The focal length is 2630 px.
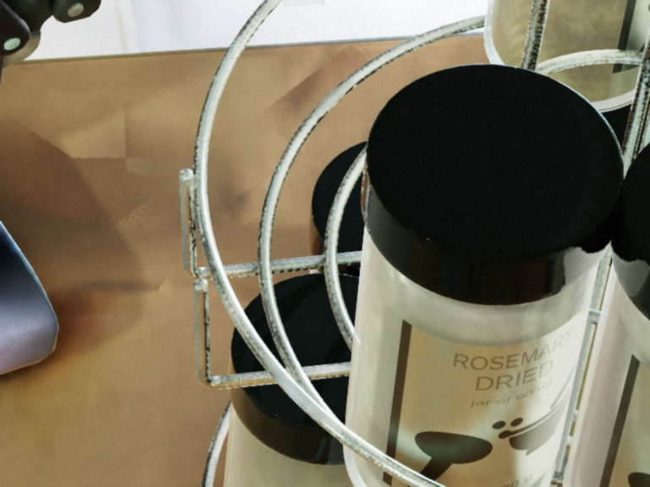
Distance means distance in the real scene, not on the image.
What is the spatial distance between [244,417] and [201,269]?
0.148ft

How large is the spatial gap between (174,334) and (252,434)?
147mm

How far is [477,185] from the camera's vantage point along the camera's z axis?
447 millimetres

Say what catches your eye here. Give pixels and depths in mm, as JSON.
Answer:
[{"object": "spice rack", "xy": [304, 397], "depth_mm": 495}]

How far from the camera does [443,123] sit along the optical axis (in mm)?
455

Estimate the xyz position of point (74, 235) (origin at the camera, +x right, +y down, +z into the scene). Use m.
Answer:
(-0.071, -0.002, 0.747)

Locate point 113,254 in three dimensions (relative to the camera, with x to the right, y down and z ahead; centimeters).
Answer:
(-6.0, 0.3, 74.3)

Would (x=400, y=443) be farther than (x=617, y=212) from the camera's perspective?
Yes

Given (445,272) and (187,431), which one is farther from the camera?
(187,431)

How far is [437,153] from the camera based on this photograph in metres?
0.451

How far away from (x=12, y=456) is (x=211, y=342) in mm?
66

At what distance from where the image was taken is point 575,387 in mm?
644

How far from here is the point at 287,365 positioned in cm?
53.5

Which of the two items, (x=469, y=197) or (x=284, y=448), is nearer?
(x=469, y=197)

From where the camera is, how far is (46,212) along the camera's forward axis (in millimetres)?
751

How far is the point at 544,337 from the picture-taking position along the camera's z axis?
1.510 feet

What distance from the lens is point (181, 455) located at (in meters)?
0.700

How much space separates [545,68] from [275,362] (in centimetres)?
9.5
